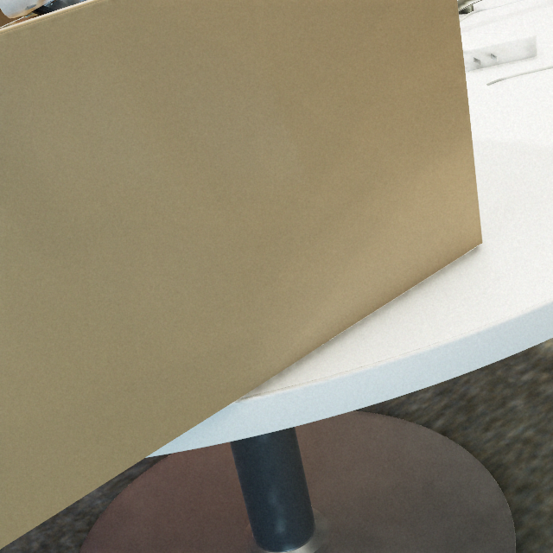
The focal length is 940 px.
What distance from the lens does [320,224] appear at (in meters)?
0.60

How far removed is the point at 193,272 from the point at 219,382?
3.02 inches

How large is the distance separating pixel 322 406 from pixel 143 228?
17.9 centimetres

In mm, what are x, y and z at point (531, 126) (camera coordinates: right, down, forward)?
(257, -151, 946)

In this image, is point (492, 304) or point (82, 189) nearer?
point (82, 189)

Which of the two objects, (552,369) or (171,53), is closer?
(171,53)

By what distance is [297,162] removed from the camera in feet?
1.88

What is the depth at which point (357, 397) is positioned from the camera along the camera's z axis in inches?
23.93

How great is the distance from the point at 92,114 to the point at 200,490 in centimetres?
128.4

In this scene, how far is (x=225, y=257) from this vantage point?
1.809 ft

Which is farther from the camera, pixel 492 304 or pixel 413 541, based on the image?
pixel 413 541

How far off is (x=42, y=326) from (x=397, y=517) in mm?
1135

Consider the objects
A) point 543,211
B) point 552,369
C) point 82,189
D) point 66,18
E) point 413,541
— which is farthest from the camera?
point 552,369

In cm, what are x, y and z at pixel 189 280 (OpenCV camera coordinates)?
(-5.0, 0.2, 53.8)

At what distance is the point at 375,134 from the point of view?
2.016 feet

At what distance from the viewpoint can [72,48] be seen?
45.0 cm

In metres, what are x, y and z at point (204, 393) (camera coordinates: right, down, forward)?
(-0.044, 0.071, 0.568)

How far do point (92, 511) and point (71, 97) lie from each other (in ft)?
4.45

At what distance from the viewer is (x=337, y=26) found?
57.1 cm

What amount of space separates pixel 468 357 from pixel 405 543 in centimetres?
90.8

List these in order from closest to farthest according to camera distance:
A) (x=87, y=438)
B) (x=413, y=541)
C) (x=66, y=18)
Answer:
(x=66, y=18)
(x=87, y=438)
(x=413, y=541)

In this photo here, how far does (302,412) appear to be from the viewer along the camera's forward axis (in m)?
0.60

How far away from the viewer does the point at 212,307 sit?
0.56m
